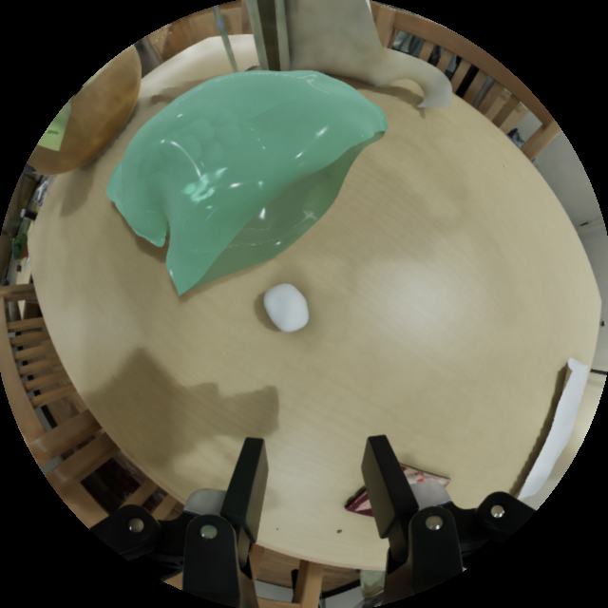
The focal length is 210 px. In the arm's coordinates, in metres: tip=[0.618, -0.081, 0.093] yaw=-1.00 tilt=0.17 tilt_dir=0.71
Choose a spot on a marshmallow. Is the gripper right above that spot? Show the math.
Marshmallow: at (294, 312)
Spot straight below the gripper: (312, 389)
Gap right in the picture ≈ -0.012 m
Gap up in the picture ≈ 0.059 m
Picture right, in the arm's axes = (cos(yaw), sin(yaw)) = (cos(-1.00), sin(-1.00)) = (0.540, -0.841)
Picture up, in the arm's axes = (-sin(yaw), cos(yaw)) = (0.841, 0.540)
Move = gap right · picture right + gap up · picture up = -0.012 · (0.540, -0.841) + 0.059 · (0.841, 0.540) = (0.043, 0.042) m
Goal = tip + move = (0.618, -0.081) + (0.043, 0.042) = (0.661, -0.039) m
Distance to move = √(0.043² + 0.042²) = 0.060 m
Lined up (within 0.02 m)? 0.060 ≥ 0.02, so no
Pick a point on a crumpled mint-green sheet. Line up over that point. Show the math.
Crumpled mint-green sheet: at (231, 213)
Spot straight below the gripper: (312, 389)
Gap right in the picture ≈ -0.036 m
Gap up in the picture ≈ 0.101 m
Picture right, in the arm's axes = (cos(yaw), sin(yaw)) = (cos(-1.00), sin(-1.00)) = (0.540, -0.841)
Picture up, in the arm's axes = (-sin(yaw), cos(yaw)) = (0.841, 0.540)
Move = gap right · picture right + gap up · picture up = -0.036 · (0.540, -0.841) + 0.101 · (0.841, 0.540) = (0.066, 0.085) m
Goal = tip + move = (0.618, -0.081) + (0.066, 0.085) = (0.684, 0.004) m
Distance to move = √(0.066² + 0.085²) = 0.108 m
Lined up before moving (within 0.02 m)? 0.108 ≥ 0.02, so no
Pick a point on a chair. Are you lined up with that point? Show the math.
Chair: at (91, 420)
Spot straight below the gripper: (312, 389)
Gap right in the picture ≈ -0.376 m
Gap up in the picture ≈ -0.136 m
Picture right, in the arm's axes = (cos(yaw), sin(yaw)) = (cos(-1.00), sin(-1.00)) = (0.540, -0.841)
Picture up, in the arm's axes = (-sin(yaw), cos(yaw)) = (0.841, 0.540)
Move = gap right · picture right + gap up · picture up = -0.376 · (0.540, -0.841) + (-0.136) · (0.841, 0.540) = (-0.317, 0.243) m
Goal = tip + move = (0.618, -0.081) + (-0.317, 0.243) = (0.301, 0.162) m
Distance to move = √((-0.317)² + 0.243²) = 0.399 m
Lined up (within 0.02 m)? 0.399 ≥ 0.02, so no
